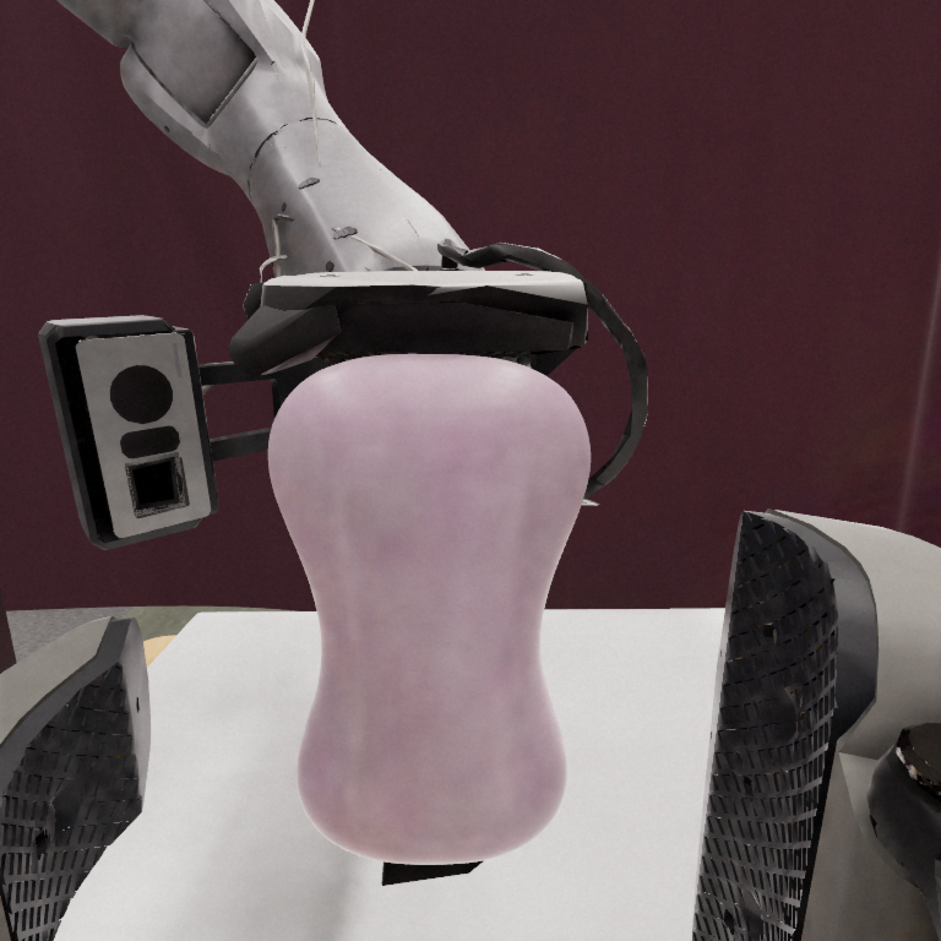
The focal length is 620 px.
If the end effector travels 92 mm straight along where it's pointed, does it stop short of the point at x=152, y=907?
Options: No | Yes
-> Yes
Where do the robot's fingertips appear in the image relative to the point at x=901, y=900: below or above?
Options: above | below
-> above
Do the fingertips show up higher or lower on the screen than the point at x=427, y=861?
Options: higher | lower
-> higher
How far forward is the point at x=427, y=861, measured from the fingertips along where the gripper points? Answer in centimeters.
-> 0.7 cm
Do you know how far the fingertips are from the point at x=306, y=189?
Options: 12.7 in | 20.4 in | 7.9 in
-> 12.7 in
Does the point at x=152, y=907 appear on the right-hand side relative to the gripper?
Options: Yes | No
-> No
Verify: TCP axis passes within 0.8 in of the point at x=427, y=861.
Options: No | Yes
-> No
